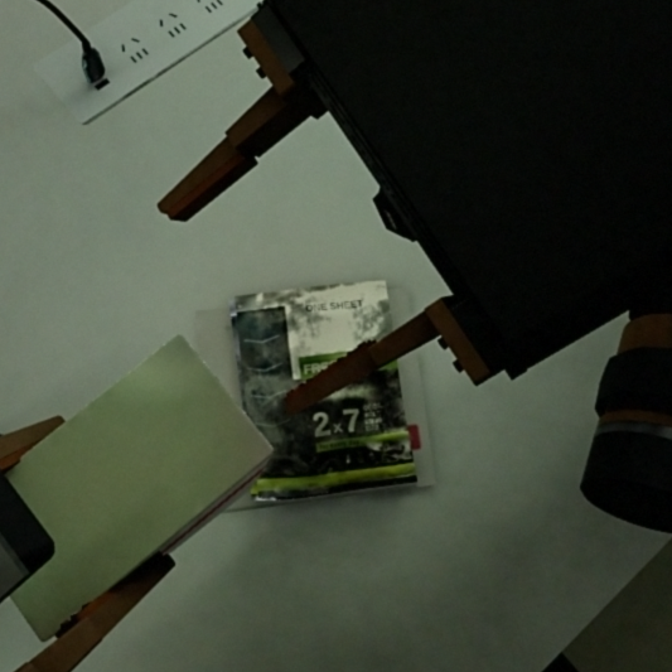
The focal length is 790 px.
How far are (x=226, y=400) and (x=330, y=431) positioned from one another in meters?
0.38

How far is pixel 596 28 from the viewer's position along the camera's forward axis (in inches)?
8.23

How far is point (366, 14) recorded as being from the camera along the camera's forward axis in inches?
8.94

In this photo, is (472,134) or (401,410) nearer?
(472,134)

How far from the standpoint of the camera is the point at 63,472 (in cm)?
21.5

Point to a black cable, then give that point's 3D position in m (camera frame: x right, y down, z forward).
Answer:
(90, 57), at (-0.201, -0.228, 0.630)

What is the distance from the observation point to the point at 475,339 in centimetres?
22.9

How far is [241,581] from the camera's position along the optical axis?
0.58 m

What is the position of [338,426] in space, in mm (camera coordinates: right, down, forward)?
(2, 68, 595)

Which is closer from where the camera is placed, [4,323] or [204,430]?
[204,430]

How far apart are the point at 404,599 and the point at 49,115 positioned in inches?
19.05

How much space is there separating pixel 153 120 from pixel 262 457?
50.8 centimetres

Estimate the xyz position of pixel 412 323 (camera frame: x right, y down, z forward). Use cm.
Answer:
(2.3, -0.4, 24.3)

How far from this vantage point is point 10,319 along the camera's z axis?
0.60m

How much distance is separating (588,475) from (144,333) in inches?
13.93

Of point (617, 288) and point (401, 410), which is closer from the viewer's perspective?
point (617, 288)

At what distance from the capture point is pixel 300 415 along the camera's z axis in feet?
1.95

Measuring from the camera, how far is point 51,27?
0.67 meters
